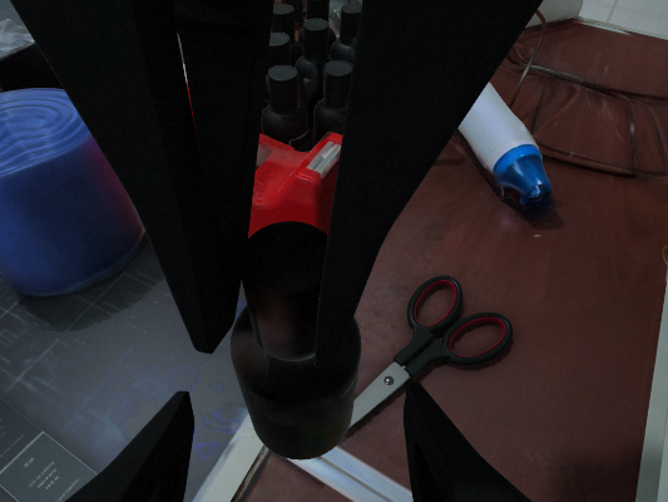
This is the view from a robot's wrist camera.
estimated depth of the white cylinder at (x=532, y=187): 354 mm.
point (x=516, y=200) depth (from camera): 356 mm.
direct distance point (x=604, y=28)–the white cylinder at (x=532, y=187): 358 mm.
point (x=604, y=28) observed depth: 578 mm.
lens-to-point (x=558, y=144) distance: 428 mm.
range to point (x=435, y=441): 101 mm.
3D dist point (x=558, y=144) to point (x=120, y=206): 364 mm.
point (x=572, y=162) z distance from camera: 406 mm.
